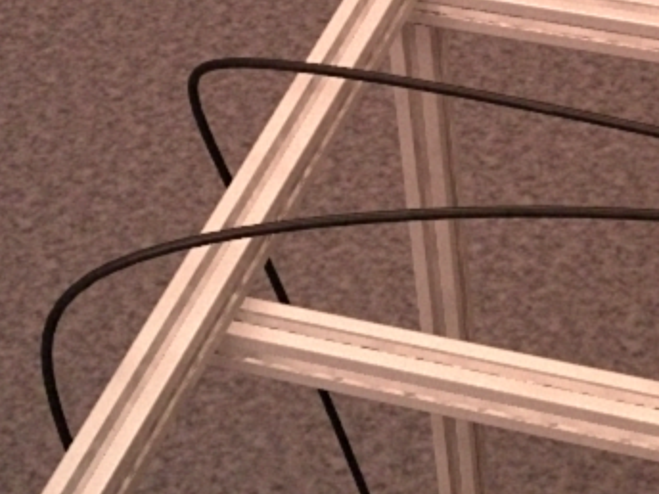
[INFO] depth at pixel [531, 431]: 0.9 m
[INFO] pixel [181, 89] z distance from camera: 2.0 m
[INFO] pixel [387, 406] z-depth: 1.7 m
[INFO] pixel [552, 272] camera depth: 1.8 m
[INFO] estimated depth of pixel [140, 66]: 2.0 m
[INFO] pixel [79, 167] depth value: 1.9 m
